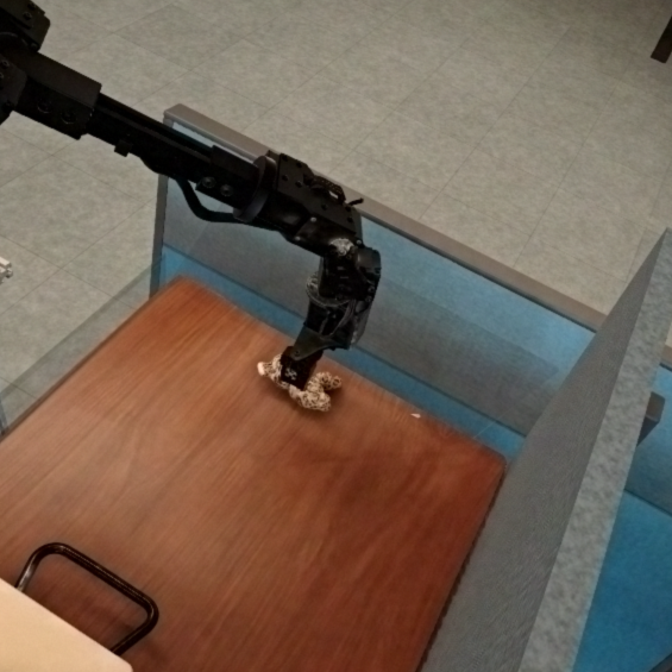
Query: What distance separates the spot at (230, 635) from the camera?
Result: 560 mm
Query: Between the drawer at (46, 550) and the spot at (52, 445), which is further from where the shot was taken?
Result: the spot at (52, 445)
Query: Find the real distance, not the image one, between the drawer at (46, 550) and the spot at (52, 445).
Result: 120 mm
Query: Range to the spot at (316, 666)?
Result: 555 mm
Query: Of the two, the spot at (380, 515) and the spot at (520, 294), which one is farther back?
Result: the spot at (520, 294)
Query: camera to the spot at (73, 513) distance pls
Result: 602 mm
Query: What's the distance to the spot at (253, 602) from the camera position?
Result: 579 mm
Query: Kindly provide the distance between the spot at (253, 602) and the spot at (520, 294).
Result: 398 mm
